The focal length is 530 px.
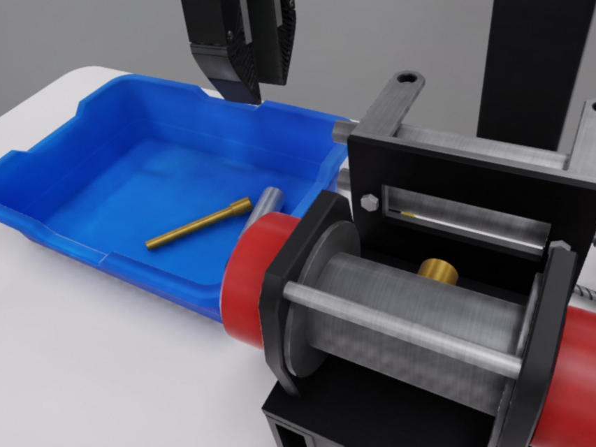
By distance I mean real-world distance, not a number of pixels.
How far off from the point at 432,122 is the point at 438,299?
173.7cm

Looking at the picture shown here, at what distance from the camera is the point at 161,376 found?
424 mm

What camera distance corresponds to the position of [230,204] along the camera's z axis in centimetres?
53.3

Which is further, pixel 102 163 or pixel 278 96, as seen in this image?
pixel 278 96

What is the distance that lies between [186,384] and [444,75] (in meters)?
1.932

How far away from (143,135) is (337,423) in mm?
491

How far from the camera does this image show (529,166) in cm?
25.8

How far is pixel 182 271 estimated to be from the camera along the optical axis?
19.60 inches

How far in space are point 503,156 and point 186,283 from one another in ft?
0.760

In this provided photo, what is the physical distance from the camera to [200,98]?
1.925ft

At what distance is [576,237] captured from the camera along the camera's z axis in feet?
0.868

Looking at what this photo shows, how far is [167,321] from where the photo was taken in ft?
1.516

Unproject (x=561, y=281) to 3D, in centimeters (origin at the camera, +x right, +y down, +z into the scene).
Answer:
(10.1, 2.2, 20.2)

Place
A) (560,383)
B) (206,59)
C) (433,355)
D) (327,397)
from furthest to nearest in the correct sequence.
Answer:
(206,59) → (327,397) → (433,355) → (560,383)

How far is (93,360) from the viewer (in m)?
0.443

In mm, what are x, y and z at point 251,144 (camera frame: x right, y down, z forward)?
(-50, -87, 579)

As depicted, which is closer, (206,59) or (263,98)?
(206,59)
